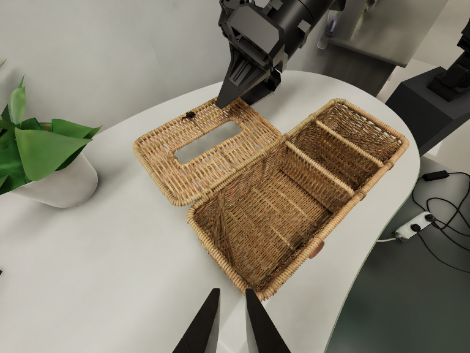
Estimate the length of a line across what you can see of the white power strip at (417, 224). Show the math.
True span ≈ 22.8 cm
Edges: (395, 239), (432, 214)
Span in the image = √((432 - 395)² + (239 - 214)²) = 45 px
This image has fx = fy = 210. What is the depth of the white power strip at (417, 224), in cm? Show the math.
Depth = focal length × true span / span in the image = 210 × 22.8 / 45 = 106.4 cm
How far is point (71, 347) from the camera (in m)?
0.261
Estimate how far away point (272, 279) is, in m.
0.221
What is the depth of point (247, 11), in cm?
20.7
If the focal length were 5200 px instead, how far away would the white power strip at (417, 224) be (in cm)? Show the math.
Depth = focal length × true span / span in the image = 5200 × 22.8 / 45 = 2634.7 cm
